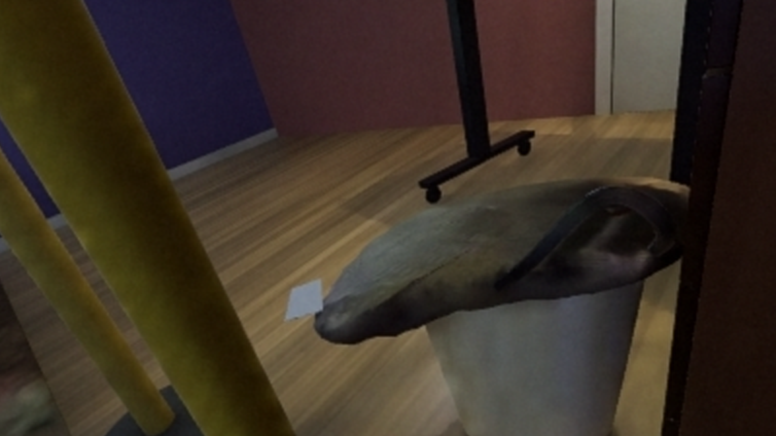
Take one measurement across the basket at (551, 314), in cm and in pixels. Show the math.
Actual span: about 47.6 cm
Edges: (285, 313), (637, 313)
Span in the image = 637 - 285 = 352 px
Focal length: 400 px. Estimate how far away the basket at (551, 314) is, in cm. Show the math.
Distance from the camera = focal length * actual span / span in the image = 400 * 47.6 / 352 = 54.1 cm
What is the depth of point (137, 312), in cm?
27.7
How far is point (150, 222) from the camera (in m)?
0.26
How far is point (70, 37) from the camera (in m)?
0.22
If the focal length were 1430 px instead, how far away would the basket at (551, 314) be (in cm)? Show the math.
Distance from the camera = focal length * actual span / span in the image = 1430 * 47.6 / 352 = 193.4 cm
